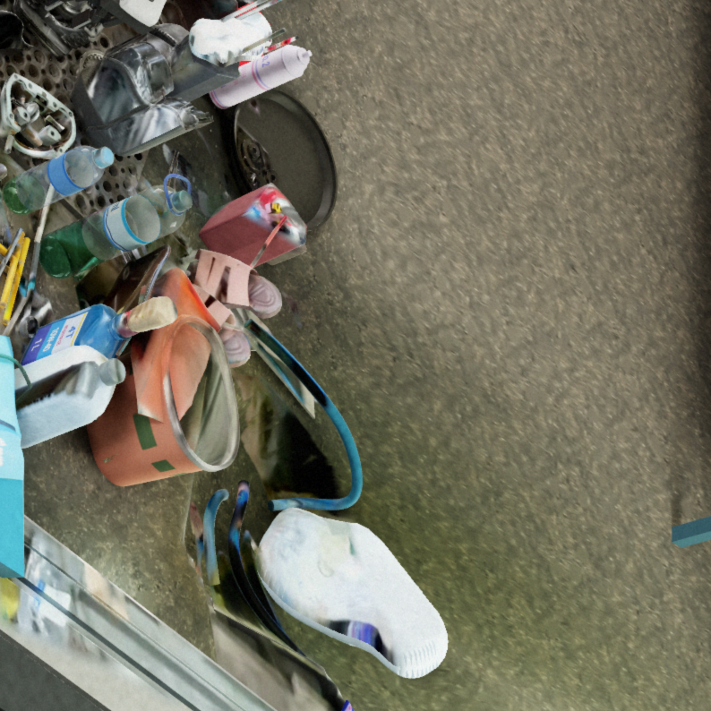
farthest of the clear water bottle at pixel x=61, y=184 and the spot at x=236, y=106:
The spot at x=236, y=106
3D distance between the clear water bottle at pixel x=61, y=184 and the spot at x=193, y=37:
0.33 m
which farther the spot at x=552, y=103 or the spot at x=253, y=621:
The spot at x=552, y=103
range to the spot at x=50, y=304:
3.89 m
the spot at x=193, y=37 depth (from camera):
3.89 m
